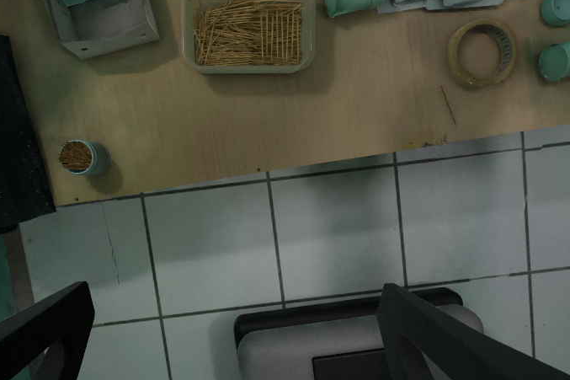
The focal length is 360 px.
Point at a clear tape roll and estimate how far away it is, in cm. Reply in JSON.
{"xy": [456, 70], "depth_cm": 50.8}
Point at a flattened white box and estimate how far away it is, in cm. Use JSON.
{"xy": [434, 2], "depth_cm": 50.8}
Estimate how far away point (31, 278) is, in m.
0.840
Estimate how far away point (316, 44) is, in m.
0.519
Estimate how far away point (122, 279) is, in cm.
84.2
